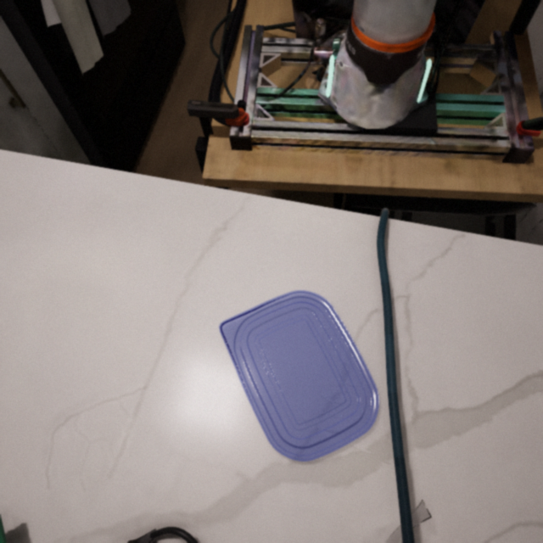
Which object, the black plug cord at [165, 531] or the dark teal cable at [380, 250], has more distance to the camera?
dark teal cable
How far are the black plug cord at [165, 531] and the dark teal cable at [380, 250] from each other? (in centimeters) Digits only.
33.4
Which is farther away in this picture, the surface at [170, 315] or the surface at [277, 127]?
surface at [277, 127]
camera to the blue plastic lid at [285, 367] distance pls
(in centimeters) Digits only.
46.5
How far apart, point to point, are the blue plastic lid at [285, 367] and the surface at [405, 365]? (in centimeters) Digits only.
12.2
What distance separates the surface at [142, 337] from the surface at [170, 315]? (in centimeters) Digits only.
3.7
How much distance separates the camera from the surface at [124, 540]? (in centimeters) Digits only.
41.2
